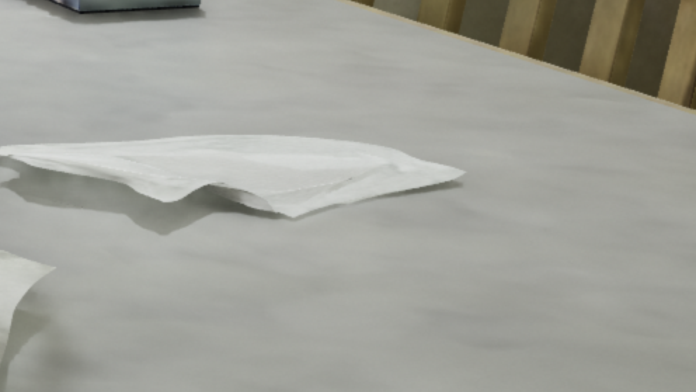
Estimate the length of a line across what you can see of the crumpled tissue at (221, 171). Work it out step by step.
Actual span ≈ 16.2 cm
Opposite edges: (0, 155), (423, 186)
Span in pixels = √((423 - 0)² + (186 - 155)²) = 424 px
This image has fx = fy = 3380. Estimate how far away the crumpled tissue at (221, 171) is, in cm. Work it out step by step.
Depth = focal length × actual span / span in pixels = 3380 × 16.2 / 424 = 129.1 cm
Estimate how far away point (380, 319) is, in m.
1.109
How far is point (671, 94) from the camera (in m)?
1.526
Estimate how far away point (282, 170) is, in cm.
129.0
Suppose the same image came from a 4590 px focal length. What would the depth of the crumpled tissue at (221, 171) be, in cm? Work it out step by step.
Depth = focal length × actual span / span in pixels = 4590 × 16.2 / 424 = 175.4 cm
